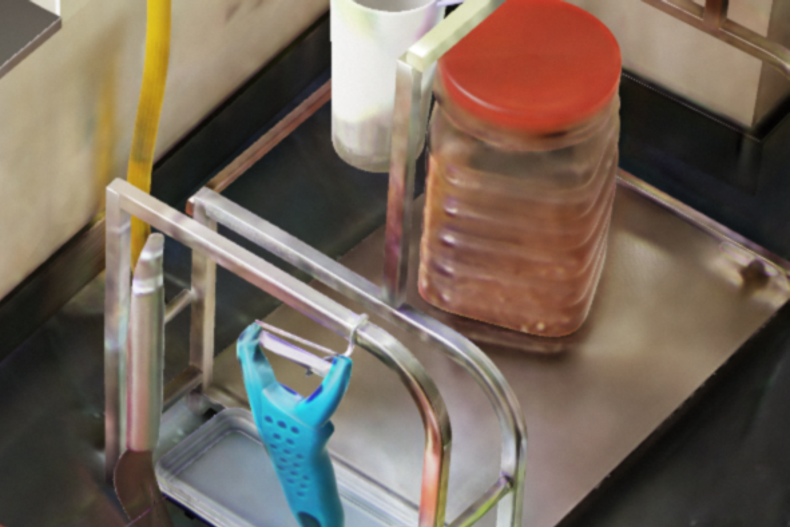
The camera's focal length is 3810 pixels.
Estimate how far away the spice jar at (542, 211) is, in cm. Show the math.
Actual span ≈ 10.8 cm
Endpoints: (425, 205), (610, 216)
Span in pixels = √((610 - 425)² + (216 - 205)²) = 185 px
Depth = focal length × actual span / span in pixels = 3810 × 10.8 / 185 = 222.4 cm
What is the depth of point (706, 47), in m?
2.237
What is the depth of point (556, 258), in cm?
211.2
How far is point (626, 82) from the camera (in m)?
2.284
